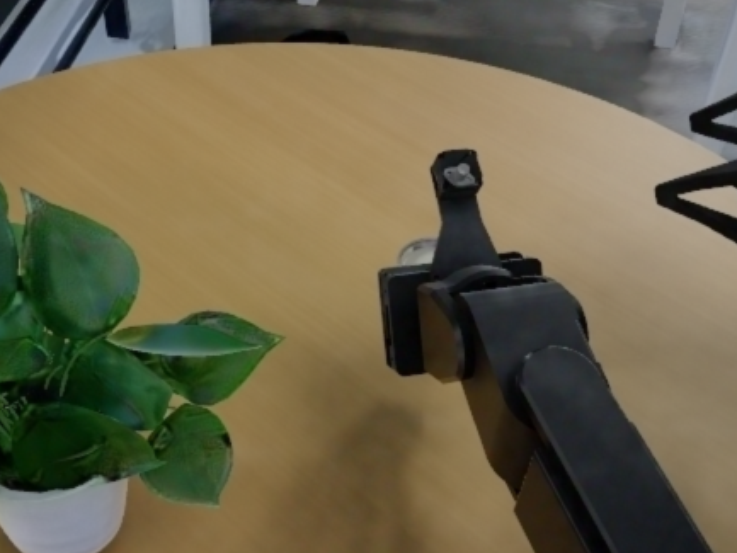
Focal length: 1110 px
Seen from the camera, pixel (545, 177) lies at a depth of 105.0 cm.
Ranking pixel (499, 305) and pixel (99, 89) by depth, the farther comes out as pixel (99, 89).
The real-world distance between pixel (150, 337) and pixel (443, 176) is approximately 20.6 cm.
Between pixel (552, 104) and pixel (416, 424), the distance is 46.1 cm.
Pixel (499, 305) lies at a distance from pixel (545, 177) of about 46.3 cm.
Measured from the camera, pixel (552, 104) is 114.4 cm away.
